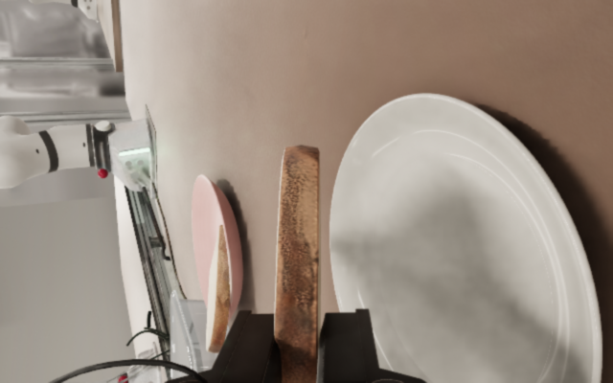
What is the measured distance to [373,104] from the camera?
0.957 feet

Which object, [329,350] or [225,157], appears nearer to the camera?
[329,350]

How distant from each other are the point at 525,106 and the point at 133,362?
16.9 cm

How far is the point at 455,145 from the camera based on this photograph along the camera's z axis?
223mm

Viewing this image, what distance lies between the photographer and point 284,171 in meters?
0.173

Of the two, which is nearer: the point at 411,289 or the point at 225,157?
the point at 411,289

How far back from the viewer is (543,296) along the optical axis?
0.620 ft

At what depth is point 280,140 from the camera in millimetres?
436

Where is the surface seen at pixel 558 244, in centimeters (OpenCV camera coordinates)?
(9.4, 2.0, 17.7)

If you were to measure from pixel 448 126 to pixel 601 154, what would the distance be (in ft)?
0.229

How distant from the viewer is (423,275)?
257 mm

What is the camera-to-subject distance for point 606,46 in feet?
0.526

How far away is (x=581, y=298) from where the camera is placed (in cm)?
16.7

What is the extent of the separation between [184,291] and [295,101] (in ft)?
2.410

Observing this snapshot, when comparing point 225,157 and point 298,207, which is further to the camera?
point 225,157

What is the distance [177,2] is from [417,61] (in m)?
0.648

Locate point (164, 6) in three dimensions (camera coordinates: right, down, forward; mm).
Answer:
(-269, -351, 899)
